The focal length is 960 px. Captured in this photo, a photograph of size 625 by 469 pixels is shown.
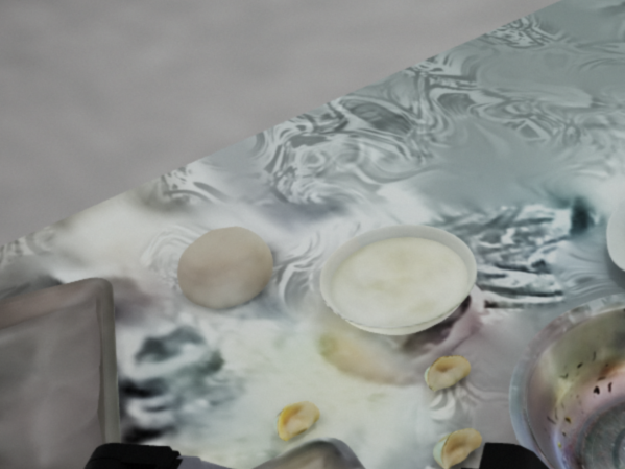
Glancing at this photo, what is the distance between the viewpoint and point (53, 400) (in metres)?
1.090

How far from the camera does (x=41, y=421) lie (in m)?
1.072

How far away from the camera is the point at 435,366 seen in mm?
1005

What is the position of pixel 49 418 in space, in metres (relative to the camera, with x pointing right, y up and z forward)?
(-0.287, -0.201, 1.073)

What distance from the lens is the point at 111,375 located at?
3.442 feet

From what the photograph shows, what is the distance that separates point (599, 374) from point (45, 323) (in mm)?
654

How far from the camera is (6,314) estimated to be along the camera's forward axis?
118.3 cm

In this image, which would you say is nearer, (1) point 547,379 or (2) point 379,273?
(1) point 547,379

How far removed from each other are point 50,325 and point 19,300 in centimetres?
4.7

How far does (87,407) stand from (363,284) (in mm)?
334

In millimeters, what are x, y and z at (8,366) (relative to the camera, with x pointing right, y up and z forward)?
(-352, -153, 1142)

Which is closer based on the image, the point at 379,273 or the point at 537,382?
the point at 537,382

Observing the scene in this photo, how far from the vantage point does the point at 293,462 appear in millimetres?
915

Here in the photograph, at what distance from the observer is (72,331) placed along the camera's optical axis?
3.819 feet

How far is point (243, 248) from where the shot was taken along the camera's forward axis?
118.8cm

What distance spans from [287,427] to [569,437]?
0.284 metres
